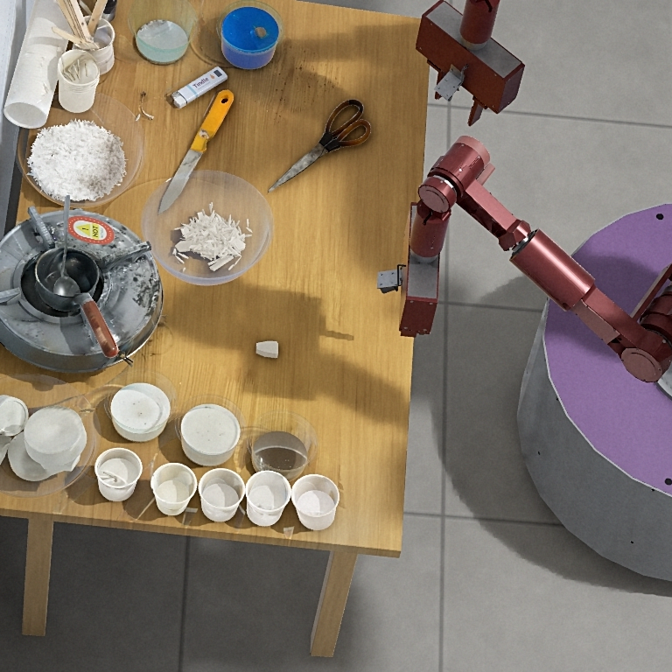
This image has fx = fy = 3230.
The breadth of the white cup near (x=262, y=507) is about 0.06m.
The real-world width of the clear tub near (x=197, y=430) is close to 0.10m.
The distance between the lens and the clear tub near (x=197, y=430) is 4.52m.
